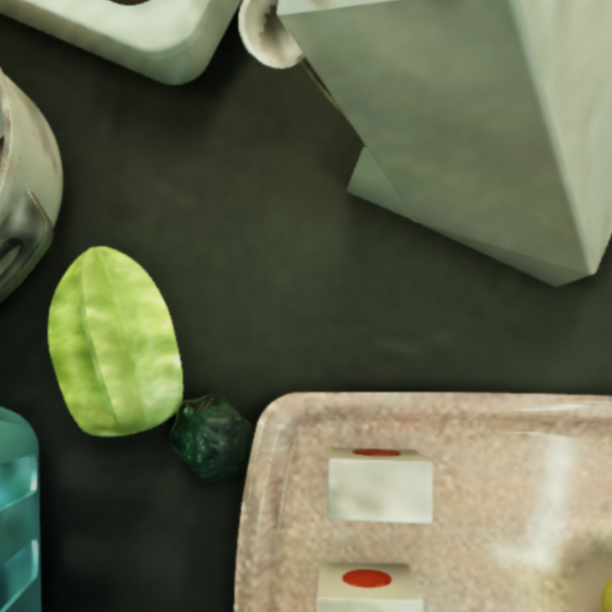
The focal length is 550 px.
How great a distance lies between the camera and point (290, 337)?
0.235 meters

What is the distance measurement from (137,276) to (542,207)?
0.146m

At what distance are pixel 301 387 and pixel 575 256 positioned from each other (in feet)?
0.382

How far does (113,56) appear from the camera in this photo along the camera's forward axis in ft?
0.810

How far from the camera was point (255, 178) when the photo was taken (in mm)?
246

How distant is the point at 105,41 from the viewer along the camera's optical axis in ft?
0.753

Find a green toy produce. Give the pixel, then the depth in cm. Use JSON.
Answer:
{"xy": [111, 398], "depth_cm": 19.2}

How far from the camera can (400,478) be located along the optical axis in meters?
0.182

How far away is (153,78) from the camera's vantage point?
0.252m

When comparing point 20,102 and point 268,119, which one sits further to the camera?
point 268,119

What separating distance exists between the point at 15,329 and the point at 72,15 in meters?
0.131

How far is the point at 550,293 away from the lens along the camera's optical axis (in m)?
0.231

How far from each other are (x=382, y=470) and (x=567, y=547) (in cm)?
9.2

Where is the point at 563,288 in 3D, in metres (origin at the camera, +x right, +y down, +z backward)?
(0.109, -0.007, -0.231)

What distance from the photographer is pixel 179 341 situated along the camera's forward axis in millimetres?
237

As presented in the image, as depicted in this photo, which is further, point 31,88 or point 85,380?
point 31,88

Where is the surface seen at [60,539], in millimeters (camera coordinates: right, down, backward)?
(-101, 96, -227)
